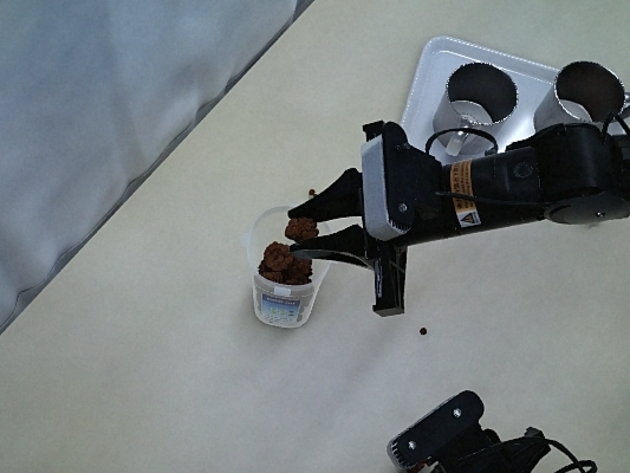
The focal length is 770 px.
Find the depth of point (346, 202). Report lengths in centimetres.
64.0
Give an estimate of the distance between point (402, 423) and point (260, 198). Report lengths in centimetres.
29.8
i need the depth for point (471, 258)
Report lengths in centimetres.
88.1
Estimate the distance between the camera and point (260, 198). Report lengths in centimetres.
88.9
